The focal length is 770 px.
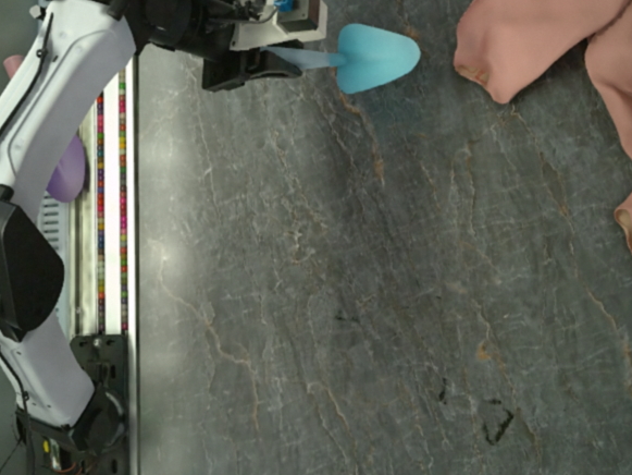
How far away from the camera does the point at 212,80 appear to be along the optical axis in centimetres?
76.6

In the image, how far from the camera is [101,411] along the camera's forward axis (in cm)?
79.6

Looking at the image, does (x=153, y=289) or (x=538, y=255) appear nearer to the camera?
(x=538, y=255)

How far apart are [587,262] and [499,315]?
11.1 cm

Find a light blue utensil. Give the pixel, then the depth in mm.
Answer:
(361, 46), 815 mm

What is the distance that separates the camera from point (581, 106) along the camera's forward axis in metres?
0.882

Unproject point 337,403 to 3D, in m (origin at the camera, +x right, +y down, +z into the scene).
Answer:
(0.025, 0.189, 0.878)

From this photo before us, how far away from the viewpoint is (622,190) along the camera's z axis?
2.833ft

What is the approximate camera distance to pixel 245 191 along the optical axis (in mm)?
928

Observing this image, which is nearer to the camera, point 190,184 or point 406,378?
point 406,378

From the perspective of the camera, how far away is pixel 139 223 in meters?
0.942

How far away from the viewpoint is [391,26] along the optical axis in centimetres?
92.8

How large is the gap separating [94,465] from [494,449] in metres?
0.462

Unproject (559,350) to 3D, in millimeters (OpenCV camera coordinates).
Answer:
(264, 122, 851)

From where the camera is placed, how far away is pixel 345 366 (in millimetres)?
882

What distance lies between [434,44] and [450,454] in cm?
47.0

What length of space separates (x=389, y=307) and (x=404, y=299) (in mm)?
19

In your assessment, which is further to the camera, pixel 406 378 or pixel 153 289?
pixel 153 289
